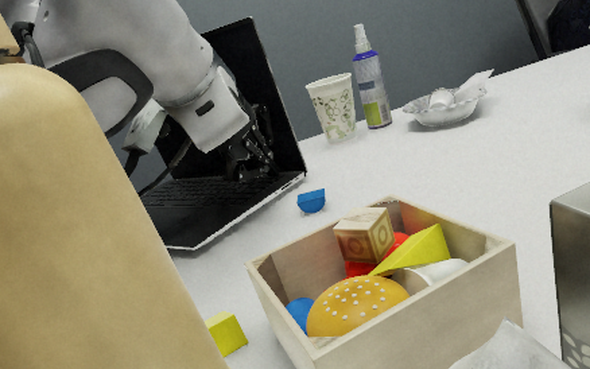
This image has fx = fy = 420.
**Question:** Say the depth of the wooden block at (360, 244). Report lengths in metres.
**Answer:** 0.281 m.

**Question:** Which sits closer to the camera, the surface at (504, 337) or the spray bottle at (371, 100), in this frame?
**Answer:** The surface at (504, 337).

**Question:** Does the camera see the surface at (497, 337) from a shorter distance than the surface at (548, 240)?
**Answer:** Yes.

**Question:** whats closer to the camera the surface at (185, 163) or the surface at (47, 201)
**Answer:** The surface at (47, 201).

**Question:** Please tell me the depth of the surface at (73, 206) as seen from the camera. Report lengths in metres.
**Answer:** 0.143 m.

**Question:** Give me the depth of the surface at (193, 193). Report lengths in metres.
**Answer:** 0.736 m.

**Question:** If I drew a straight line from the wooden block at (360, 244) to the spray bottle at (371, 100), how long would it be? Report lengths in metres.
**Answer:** 0.585 m.

